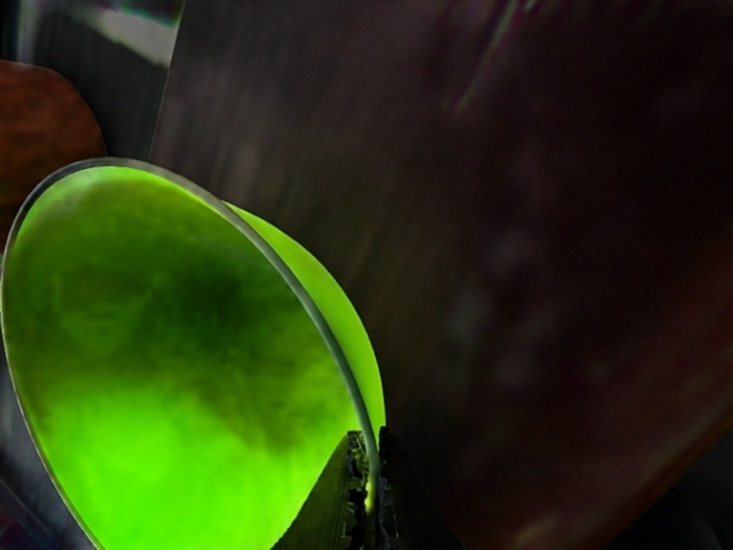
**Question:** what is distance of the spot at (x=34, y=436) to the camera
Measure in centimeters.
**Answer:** 13.4 centimeters

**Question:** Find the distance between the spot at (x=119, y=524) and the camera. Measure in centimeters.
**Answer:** 13.4 centimeters

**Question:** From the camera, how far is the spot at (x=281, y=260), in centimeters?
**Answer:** 7.4 centimeters

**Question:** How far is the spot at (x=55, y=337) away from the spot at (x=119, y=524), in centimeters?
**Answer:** 5.9 centimeters

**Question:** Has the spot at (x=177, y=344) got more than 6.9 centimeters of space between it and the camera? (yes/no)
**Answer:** Yes

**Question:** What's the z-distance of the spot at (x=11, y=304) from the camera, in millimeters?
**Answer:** 124 millimeters

